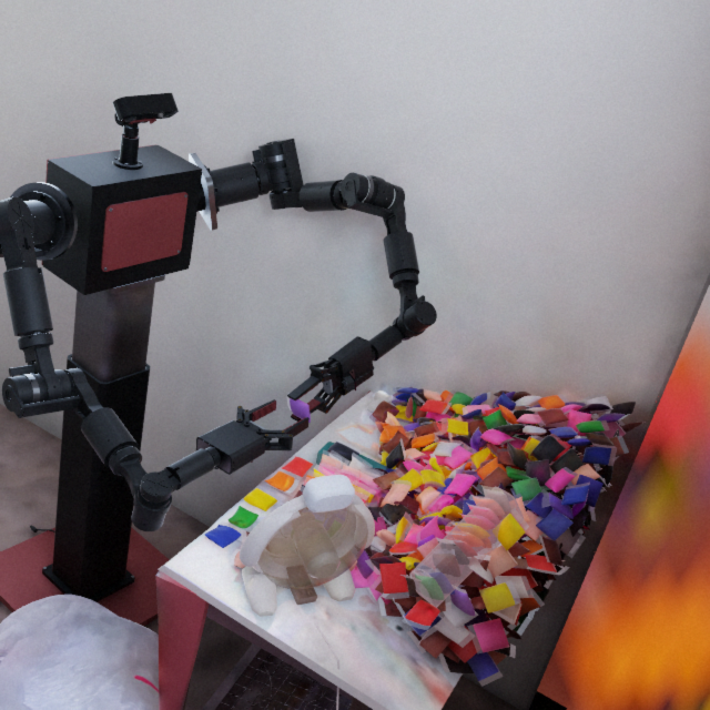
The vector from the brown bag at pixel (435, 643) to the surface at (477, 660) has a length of 0.3 ft.
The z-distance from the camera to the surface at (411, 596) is 6.2 ft.
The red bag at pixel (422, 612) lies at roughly 5.9 ft from the camera.
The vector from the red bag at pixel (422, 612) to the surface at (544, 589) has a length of 1.1 ft.
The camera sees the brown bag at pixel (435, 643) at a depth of 6.0 ft.
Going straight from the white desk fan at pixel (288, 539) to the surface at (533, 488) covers 1.8 ft.
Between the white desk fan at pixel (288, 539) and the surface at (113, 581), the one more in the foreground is the white desk fan at pixel (288, 539).
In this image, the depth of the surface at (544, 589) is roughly 6.6 ft.
